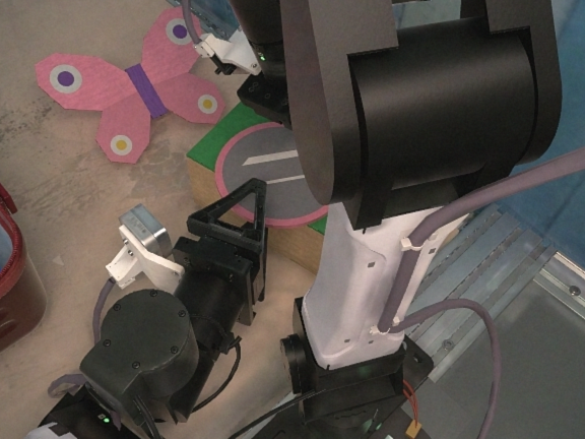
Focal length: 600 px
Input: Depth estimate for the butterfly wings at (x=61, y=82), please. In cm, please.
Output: approx. 68.5 centimetres
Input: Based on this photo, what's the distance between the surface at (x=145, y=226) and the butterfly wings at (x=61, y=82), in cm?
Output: approx. 27.4 centimetres
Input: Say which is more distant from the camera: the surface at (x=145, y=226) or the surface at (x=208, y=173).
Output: the surface at (x=208, y=173)
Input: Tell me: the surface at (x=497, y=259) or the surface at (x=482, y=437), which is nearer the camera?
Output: the surface at (x=482, y=437)
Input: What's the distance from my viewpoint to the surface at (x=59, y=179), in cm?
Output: approx. 68.6 centimetres
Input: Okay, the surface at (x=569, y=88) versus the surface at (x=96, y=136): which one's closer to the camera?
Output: the surface at (x=569, y=88)
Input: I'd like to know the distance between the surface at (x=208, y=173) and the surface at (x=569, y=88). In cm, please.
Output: approx. 34.6 centimetres
